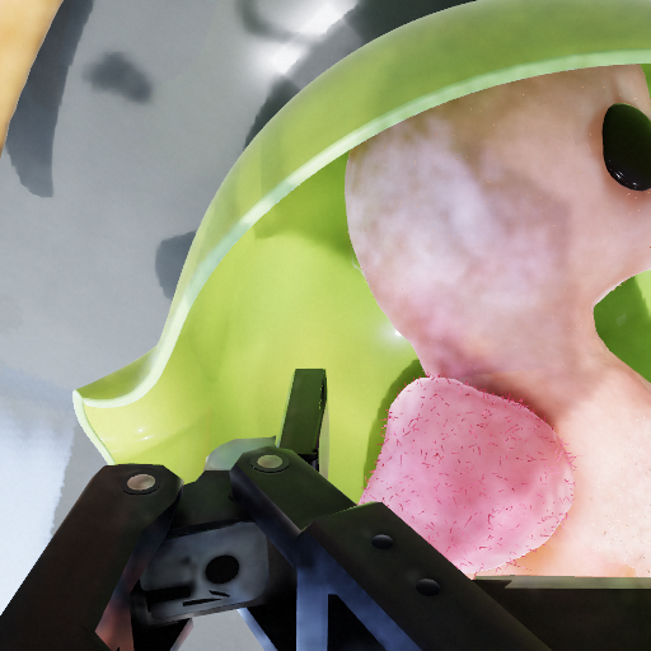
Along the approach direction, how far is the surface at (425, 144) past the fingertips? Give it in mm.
24 millimetres
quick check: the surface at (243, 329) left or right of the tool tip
left
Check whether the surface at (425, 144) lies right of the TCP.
no
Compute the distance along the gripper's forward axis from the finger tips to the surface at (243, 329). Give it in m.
0.07 metres
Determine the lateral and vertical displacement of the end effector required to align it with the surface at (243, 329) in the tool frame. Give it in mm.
left by 64 millimetres, down by 11 millimetres
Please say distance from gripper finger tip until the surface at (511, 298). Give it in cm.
2 centimetres
